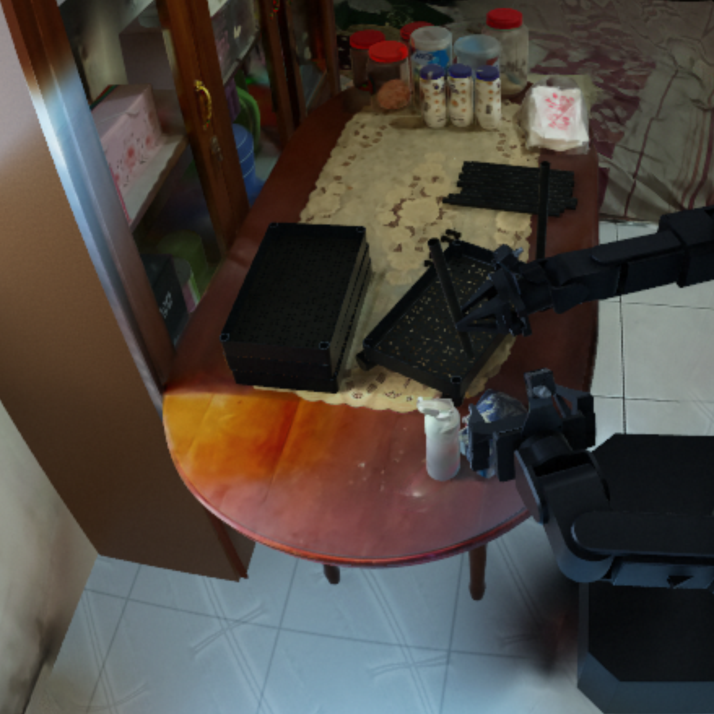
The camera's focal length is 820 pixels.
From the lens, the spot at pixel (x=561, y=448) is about 0.82 m away.
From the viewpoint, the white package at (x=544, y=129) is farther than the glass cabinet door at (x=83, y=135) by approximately 0.69 m.
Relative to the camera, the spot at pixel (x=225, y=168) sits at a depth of 1.61 m.
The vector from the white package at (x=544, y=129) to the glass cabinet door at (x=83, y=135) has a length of 1.09 m.
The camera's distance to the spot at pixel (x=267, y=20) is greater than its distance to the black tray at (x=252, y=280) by 0.27 m.
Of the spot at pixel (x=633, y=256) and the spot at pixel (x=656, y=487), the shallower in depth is the spot at pixel (x=633, y=256).
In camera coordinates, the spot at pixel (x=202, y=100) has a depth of 1.46 m.
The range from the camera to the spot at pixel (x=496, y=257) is 1.14 m.
